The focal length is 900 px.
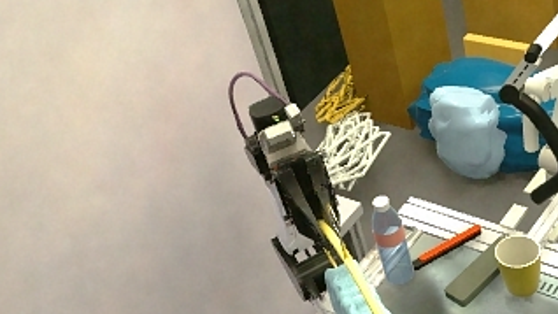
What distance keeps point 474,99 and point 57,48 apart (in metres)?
1.961

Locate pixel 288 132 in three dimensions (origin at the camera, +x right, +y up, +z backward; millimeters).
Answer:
(13, 32, -1169)

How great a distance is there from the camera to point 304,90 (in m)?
1.681

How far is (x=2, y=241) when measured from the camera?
1235 millimetres

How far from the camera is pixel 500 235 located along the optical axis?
1813 mm

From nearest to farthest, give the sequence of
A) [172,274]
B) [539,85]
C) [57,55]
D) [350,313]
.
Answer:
[350,313] < [57,55] < [172,274] < [539,85]

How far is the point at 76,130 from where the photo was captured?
1284mm

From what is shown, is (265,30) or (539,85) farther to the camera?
(539,85)

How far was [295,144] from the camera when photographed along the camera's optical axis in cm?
121.0

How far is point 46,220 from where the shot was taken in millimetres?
1282

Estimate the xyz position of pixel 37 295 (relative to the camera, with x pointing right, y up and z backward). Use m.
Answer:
(-0.350, -0.201, -1.303)

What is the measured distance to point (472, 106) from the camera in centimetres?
292.6

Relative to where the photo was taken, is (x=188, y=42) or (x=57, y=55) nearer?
(x=57, y=55)

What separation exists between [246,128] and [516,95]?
519mm

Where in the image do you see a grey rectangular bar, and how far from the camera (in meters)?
[479,278], 1.750 meters

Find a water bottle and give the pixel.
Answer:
(383, 237)

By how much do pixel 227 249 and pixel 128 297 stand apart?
0.730 ft

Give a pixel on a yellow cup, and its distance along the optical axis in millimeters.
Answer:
[509,253], 1731 millimeters

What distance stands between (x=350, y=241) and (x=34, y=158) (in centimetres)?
102.3

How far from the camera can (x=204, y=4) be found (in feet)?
4.633

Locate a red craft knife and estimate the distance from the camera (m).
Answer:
(441, 249), 1.841 m
